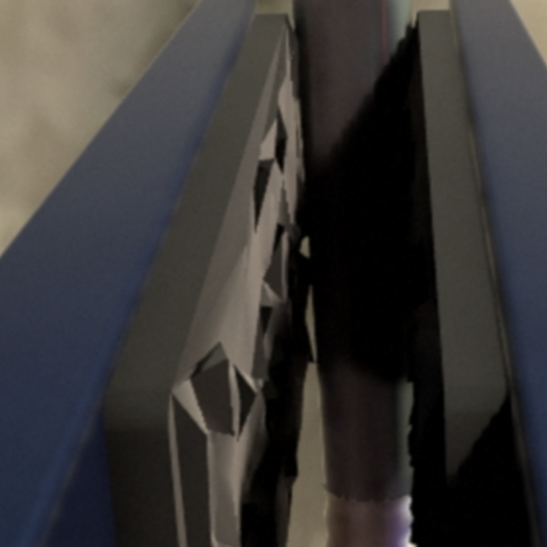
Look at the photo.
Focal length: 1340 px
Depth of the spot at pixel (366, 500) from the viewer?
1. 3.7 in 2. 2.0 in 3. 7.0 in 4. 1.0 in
1. 3.7 in
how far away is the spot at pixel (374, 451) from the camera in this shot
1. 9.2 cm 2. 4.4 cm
1. 9.2 cm
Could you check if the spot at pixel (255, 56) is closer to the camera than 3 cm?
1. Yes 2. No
2. No
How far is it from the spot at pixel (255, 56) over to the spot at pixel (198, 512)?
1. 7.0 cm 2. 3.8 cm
2. 3.8 cm
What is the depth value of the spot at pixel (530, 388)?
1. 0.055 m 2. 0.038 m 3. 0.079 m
2. 0.038 m
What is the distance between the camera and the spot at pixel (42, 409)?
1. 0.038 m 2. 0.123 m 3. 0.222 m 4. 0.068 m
1. 0.038 m
